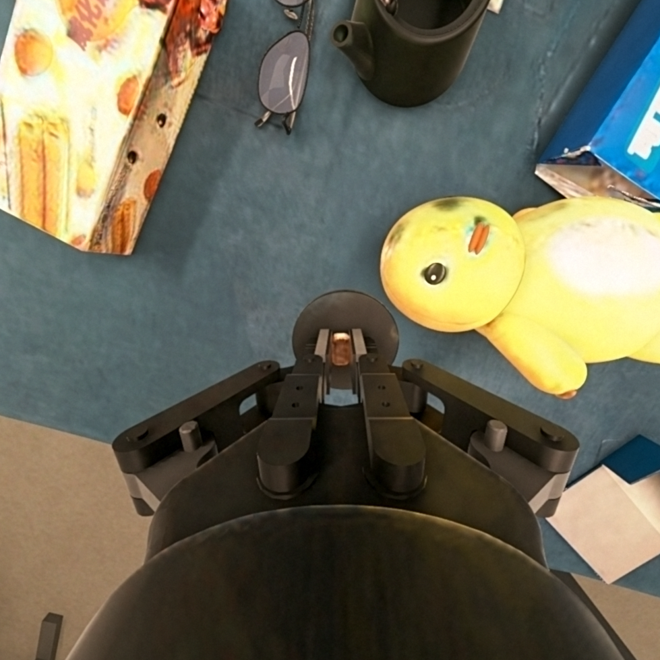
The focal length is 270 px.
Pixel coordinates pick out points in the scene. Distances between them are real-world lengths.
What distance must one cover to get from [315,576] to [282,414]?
0.05 metres

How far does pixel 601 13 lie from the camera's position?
0.20m

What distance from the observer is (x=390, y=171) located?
0.760ft

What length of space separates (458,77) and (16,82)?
1.045ft

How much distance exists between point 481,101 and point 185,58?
23.4 cm

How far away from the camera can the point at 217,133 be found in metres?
0.23

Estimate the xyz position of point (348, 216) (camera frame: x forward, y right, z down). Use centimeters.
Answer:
(24.1, 1.7, -10.4)

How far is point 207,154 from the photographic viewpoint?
23.1 cm

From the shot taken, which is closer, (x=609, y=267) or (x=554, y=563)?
(x=609, y=267)

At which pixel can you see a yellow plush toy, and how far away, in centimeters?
(514,285), 16.3 centimeters

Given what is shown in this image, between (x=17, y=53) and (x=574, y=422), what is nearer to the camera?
(x=17, y=53)

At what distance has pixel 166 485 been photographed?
0.07 metres

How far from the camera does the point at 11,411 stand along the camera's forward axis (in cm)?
29.4

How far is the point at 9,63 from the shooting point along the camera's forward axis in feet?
0.58

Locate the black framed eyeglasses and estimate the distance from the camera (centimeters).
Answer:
(274,95), 21.0 centimeters

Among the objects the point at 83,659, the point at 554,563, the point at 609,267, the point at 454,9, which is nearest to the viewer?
the point at 83,659

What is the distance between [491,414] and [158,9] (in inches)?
11.46

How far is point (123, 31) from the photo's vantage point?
0.17 m

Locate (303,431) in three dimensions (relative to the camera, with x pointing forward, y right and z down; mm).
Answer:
(67, -7, 25)
